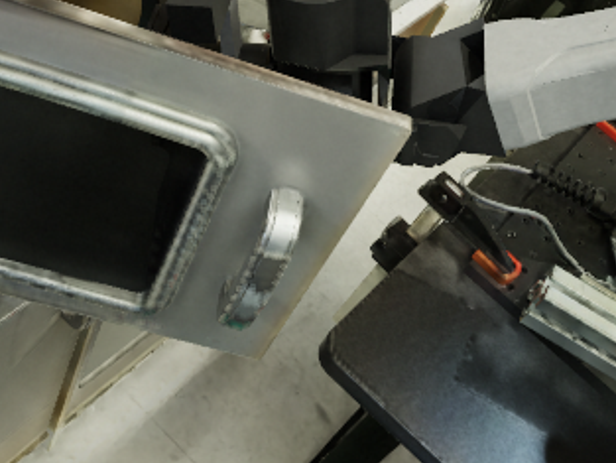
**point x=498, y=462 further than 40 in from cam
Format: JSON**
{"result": false}

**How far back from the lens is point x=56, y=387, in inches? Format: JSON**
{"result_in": 43.5}

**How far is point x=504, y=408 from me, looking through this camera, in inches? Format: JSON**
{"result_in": 27.9}

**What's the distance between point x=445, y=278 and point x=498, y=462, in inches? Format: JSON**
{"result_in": 6.1}

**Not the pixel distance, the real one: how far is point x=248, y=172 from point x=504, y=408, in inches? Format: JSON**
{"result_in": 14.0}

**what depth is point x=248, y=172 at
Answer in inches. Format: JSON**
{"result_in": 17.8}

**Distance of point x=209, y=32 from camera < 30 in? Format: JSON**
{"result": true}

